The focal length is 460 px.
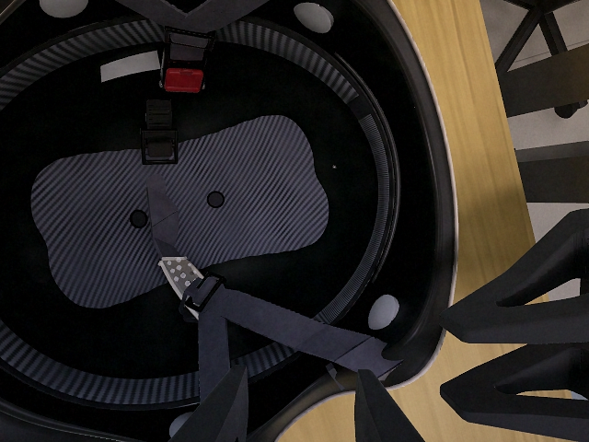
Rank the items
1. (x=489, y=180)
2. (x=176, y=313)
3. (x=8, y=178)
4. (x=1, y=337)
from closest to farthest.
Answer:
(x=1, y=337) < (x=8, y=178) < (x=176, y=313) < (x=489, y=180)

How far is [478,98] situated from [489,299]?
306mm

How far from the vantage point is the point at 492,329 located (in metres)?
0.117

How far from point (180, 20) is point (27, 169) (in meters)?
0.117

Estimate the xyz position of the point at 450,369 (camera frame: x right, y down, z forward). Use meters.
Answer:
(0.135, 0.128, 0.393)

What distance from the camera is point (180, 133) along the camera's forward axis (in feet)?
0.924

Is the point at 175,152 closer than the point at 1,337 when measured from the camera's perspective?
No

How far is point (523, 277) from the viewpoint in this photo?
13.9 centimetres

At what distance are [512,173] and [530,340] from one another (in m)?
0.328

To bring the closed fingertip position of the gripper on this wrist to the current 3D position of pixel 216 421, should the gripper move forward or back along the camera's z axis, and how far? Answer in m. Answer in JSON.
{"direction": "back", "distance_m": 0.028}

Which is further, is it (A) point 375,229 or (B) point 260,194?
(B) point 260,194

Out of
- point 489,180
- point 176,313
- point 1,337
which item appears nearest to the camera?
point 1,337

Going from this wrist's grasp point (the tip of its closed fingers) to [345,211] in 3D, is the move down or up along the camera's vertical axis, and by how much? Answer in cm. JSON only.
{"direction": "up", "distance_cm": 4.5}

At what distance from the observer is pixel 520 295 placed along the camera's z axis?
136mm

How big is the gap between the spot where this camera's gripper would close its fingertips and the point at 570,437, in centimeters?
7.3

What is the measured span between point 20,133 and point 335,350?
18.3 centimetres

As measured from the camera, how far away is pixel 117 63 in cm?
23.0

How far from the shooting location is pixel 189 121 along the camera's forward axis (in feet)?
0.914

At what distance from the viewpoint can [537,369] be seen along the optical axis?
14.6 cm

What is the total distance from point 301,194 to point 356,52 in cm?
10.0

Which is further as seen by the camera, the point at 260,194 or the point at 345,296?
the point at 260,194

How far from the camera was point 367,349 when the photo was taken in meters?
0.189

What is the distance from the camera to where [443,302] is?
0.647 feet

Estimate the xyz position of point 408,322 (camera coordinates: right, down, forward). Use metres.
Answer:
(0.047, 0.042, 0.188)

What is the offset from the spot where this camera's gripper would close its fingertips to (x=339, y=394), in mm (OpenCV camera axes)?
(20, 44, 111)

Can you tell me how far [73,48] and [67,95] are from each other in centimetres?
3.7

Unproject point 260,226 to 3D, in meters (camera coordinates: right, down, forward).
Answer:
(-0.021, 0.003, 0.291)
